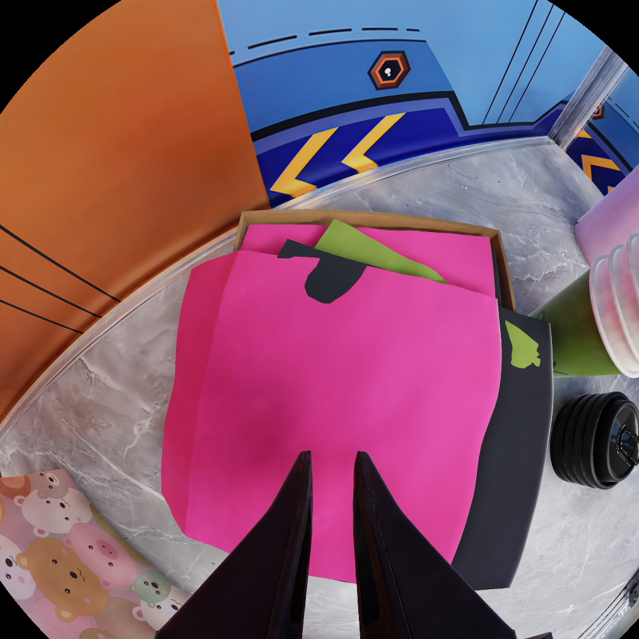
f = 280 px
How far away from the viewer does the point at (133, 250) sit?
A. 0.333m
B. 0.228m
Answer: B. 0.228m
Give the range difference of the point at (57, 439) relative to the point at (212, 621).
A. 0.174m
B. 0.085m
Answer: A. 0.174m
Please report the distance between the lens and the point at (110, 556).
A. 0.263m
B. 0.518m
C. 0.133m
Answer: C. 0.133m
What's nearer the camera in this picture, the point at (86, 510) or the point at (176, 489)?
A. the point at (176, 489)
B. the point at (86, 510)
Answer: A. the point at (176, 489)
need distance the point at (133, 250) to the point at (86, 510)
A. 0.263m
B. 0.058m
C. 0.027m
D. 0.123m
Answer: A. 0.263m
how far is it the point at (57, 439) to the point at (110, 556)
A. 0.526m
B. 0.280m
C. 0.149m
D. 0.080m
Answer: C. 0.149m
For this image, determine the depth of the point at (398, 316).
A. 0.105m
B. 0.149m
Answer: B. 0.149m
